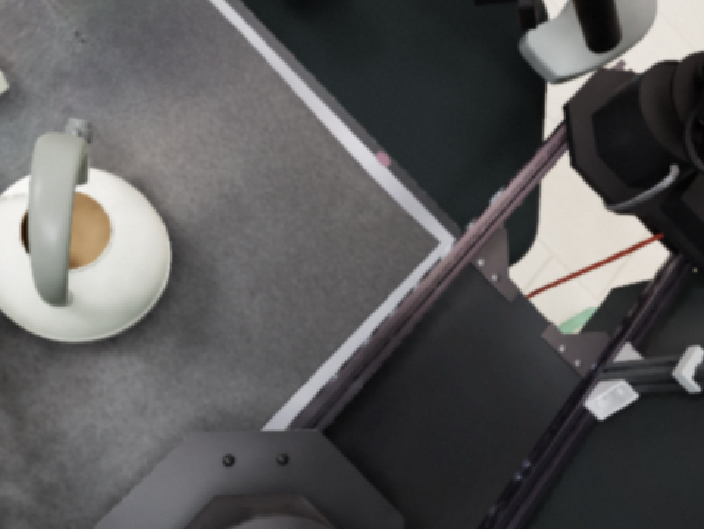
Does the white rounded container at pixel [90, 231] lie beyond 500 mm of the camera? Nope
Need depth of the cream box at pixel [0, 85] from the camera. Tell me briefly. Roughly 412 mm from the viewpoint.
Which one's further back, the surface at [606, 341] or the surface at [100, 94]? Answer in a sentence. The surface at [606, 341] is further away.
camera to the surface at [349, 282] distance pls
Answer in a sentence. The depth is 465 mm.
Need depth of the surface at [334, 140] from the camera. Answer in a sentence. That's 497 mm.
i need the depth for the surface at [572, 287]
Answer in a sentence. The depth is 1473 mm.
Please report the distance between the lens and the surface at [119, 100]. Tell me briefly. Roughly 446 mm from the viewpoint.
